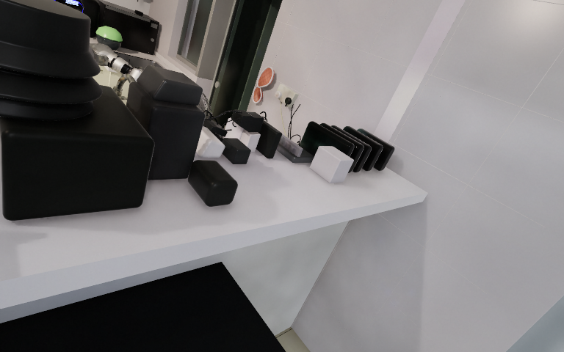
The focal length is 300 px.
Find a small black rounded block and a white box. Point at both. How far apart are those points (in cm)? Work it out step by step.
Small black rounded block: at (213, 190), depth: about 52.9 cm
White box: at (325, 160), depth: about 87.9 cm
Difference in the image plane: about 25.9 cm
Depth difference = 87.9 - 52.9 = 35.0 cm
Total distance = sqrt(difference in the image plane^2 + depth difference^2) = sqrt(25.9^2 + 35.0^2) = 43.5 cm
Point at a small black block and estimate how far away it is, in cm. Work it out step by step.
Position in the image: (232, 155)
Edges: (222, 140), (247, 161)
Size in the image = sqrt((247 - 222)^2 + (161 - 140)^2) = 33 px
Real size: about 8.4 cm
Depth = focal length * real size / size in the image = 300 * 8.4 / 33 = 76.4 cm
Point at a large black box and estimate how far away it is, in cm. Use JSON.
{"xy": [77, 163], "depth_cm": 38.0}
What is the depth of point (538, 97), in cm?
92.7
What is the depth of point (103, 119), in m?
0.429
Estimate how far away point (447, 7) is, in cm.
109.6
